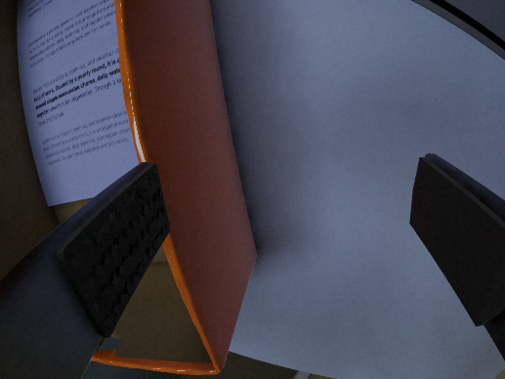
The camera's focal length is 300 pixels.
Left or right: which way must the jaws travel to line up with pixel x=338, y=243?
Right.
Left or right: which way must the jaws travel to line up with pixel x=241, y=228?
Left.
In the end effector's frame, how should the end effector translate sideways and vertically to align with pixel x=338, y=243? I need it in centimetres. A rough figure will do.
Right 5 centimetres / down 12 centimetres.
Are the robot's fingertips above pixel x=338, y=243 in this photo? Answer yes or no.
Yes.
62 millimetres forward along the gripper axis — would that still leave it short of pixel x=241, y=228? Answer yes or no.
Yes.
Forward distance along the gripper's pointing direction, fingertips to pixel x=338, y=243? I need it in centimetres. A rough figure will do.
15 centimetres.
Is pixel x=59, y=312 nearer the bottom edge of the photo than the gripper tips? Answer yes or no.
Yes.
